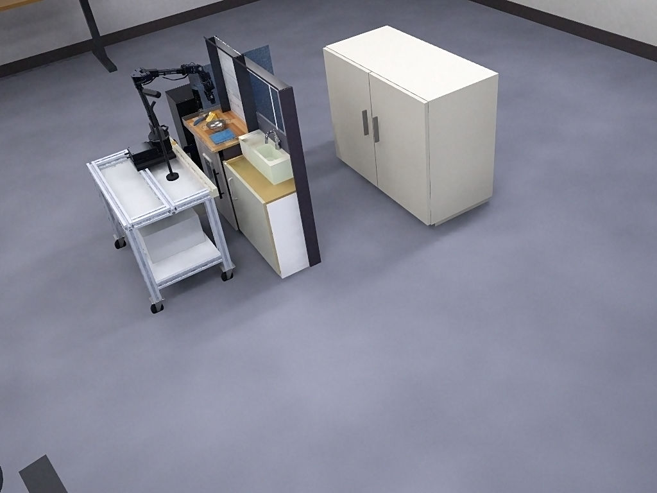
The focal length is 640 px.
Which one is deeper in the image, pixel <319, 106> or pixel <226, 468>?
pixel <319, 106>
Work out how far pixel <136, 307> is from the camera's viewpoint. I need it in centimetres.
295 centimetres
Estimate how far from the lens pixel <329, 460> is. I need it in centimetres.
221 centimetres
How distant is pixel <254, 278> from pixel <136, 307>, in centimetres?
56 centimetres
